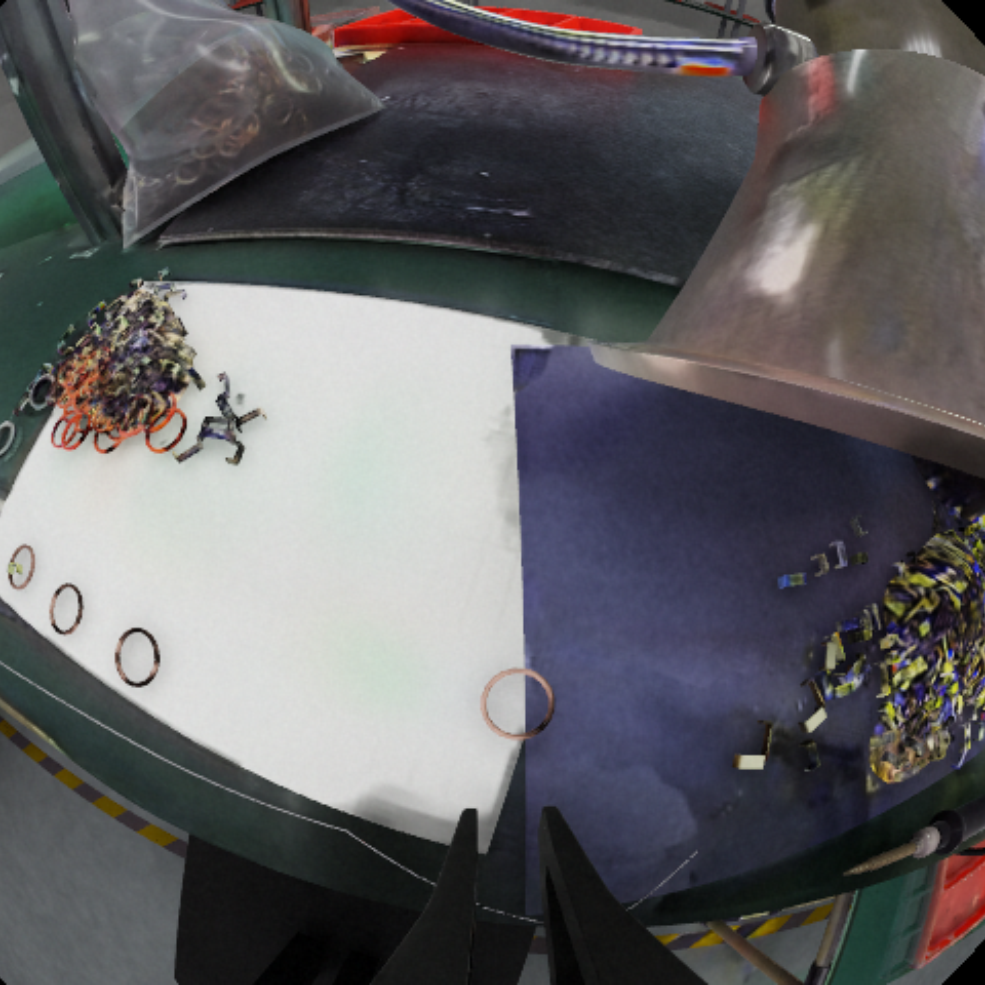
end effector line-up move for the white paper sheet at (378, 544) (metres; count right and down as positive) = [-0.043, -0.036]
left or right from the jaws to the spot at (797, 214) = right
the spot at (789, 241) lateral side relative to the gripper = right
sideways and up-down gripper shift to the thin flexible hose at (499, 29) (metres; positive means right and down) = [+0.000, -0.216]
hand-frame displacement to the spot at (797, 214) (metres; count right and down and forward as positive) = [+0.058, -0.139, +0.018]
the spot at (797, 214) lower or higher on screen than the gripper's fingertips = higher
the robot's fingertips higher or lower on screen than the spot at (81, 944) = higher
